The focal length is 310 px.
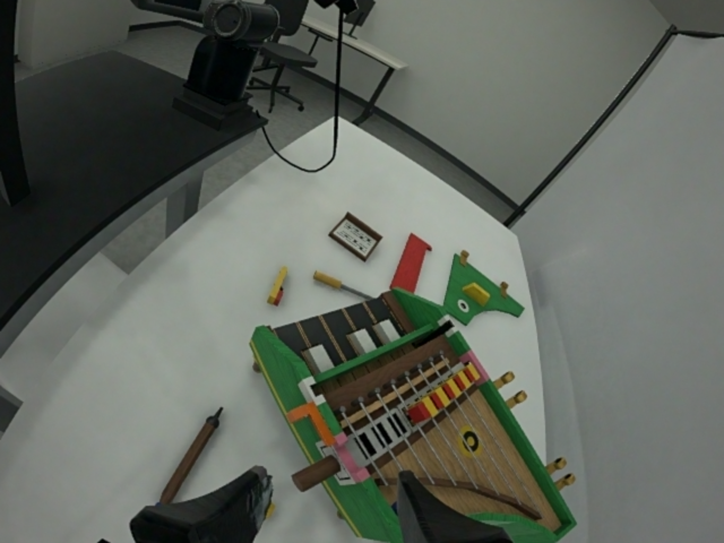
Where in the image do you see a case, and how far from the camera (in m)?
[481, 475], 0.225 m

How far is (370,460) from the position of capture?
0.614 ft

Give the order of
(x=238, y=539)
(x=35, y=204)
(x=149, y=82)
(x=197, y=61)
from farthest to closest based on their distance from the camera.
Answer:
(x=149, y=82)
(x=197, y=61)
(x=35, y=204)
(x=238, y=539)

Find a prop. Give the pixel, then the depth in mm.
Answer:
(203,432), 228 mm

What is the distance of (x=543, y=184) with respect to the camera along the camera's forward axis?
3.622 feet

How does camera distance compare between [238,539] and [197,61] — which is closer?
[238,539]

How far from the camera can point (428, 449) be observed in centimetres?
22.2

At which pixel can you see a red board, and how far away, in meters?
(410,256), 0.547 meters

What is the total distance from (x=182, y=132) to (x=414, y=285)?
1.396 feet

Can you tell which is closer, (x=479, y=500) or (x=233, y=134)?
(x=479, y=500)

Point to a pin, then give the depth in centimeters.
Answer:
(326, 279), 41.4 centimeters

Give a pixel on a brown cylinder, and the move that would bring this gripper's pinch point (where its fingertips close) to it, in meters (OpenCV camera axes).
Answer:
[315, 471], offset (-0.017, 0.030, 0.055)

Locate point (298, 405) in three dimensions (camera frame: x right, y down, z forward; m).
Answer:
(-0.048, 0.100, 0.215)

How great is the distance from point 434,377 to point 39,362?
901 mm

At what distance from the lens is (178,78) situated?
451 millimetres

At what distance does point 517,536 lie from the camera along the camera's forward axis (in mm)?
211

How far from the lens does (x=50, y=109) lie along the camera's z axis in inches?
10.09

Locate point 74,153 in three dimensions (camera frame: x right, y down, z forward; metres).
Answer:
(-0.351, -0.144, 0.248)

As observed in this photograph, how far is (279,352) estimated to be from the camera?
22.0 cm

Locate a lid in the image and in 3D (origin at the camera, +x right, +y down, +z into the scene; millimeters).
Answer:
(460,287), at (185, 31, 566)

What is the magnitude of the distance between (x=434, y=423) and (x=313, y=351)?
118mm

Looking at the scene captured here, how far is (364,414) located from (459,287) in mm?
403

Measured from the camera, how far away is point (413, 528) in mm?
82
